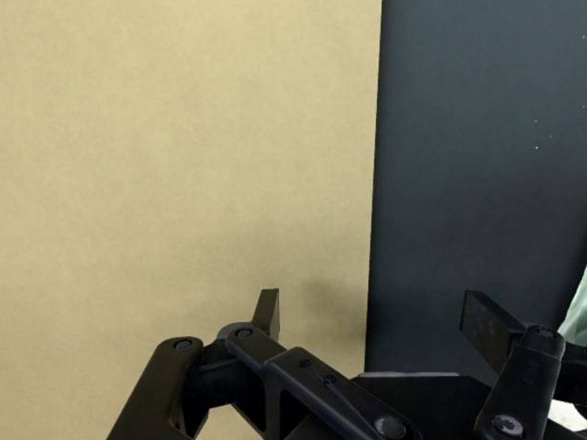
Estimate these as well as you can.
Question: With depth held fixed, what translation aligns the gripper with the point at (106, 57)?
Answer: left: 0.120m / up: 0.111m

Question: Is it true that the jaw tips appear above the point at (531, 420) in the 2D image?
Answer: yes

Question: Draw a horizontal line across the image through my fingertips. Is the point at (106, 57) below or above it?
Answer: above

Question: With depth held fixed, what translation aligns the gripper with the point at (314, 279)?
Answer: left: 0.026m / up: 0.003m

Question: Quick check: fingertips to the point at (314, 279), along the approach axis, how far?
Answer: approximately 0.015m

